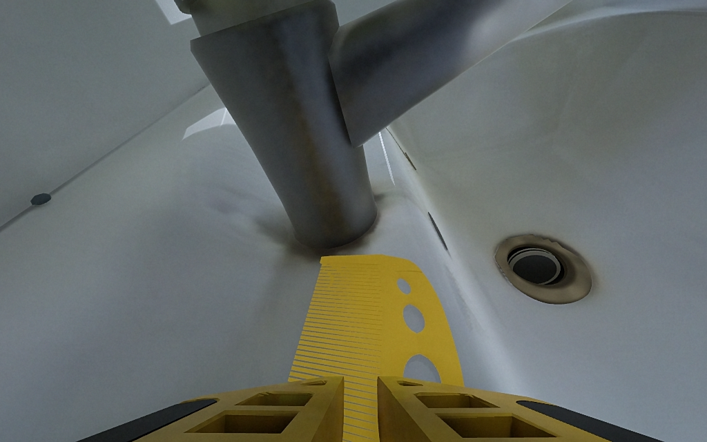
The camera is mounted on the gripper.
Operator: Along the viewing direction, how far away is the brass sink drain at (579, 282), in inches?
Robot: approximately 6.9 inches
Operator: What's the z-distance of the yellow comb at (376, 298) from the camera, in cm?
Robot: approximately 8.3 centimeters
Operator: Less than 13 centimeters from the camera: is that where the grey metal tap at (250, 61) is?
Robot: yes
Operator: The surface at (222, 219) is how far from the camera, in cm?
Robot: approximately 10.1 centimeters
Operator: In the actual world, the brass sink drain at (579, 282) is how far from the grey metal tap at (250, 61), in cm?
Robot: approximately 26.2 centimeters
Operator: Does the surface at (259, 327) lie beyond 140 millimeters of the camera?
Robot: no
